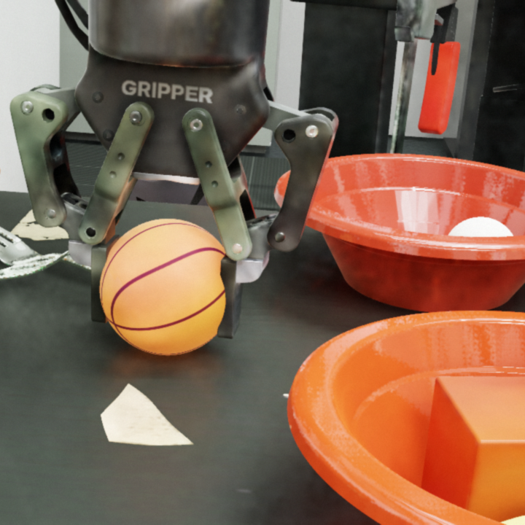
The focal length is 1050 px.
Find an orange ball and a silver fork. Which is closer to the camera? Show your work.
Orange ball: at (181, 300), depth ≈ 45.0 cm
Silver fork: at (18, 253), depth ≈ 59.4 cm
Compare the depths: 45.0 < 59.4
Closer: orange ball
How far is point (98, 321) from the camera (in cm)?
48.0
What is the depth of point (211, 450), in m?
0.406
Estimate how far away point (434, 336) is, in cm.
39.9
